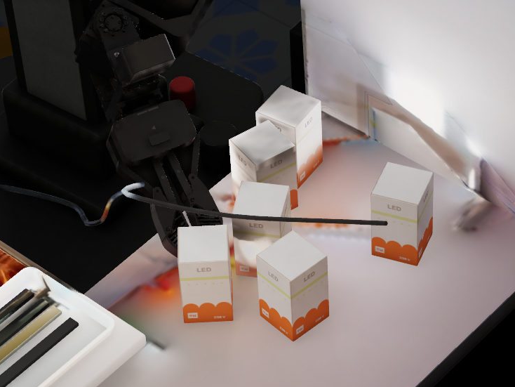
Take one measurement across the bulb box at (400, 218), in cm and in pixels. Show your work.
Physical size ≈ 10.0 cm
Endpoints: (400, 261), (402, 165)
Size in the image = √((402 − 400)² + (261 − 165)²) = 96 px
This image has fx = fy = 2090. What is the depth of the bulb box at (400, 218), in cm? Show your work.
Depth = focal length × physical size / size in the image = 2090 × 10.0 / 96 = 217.7 cm
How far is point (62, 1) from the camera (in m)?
2.624
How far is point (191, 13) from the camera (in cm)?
212.9
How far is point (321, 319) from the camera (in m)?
2.062
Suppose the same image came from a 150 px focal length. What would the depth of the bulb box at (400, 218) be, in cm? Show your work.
Depth = focal length × physical size / size in the image = 150 × 10.0 / 96 = 15.6 cm
